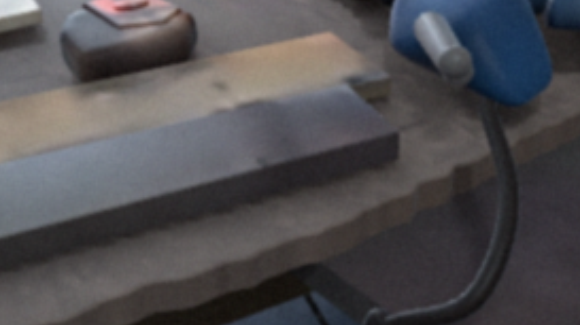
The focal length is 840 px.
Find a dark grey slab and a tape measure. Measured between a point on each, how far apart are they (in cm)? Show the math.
Dark grey slab: at (98, 196), depth ≈ 37.8 cm
Tape measure: at (109, 52), depth ≈ 50.3 cm
Offset across the image ≈ 7.9 cm
Depth offset = 50.3 - 37.8 = 12.5 cm
Straight-line distance = √(offset across the image² + depth offset²) = √(7.9² + 12.5²) = 14.8 cm
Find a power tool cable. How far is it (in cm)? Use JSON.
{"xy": [504, 247], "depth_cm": 32.5}
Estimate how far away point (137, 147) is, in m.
0.41
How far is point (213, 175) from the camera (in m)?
0.39
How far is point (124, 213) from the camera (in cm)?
37.4
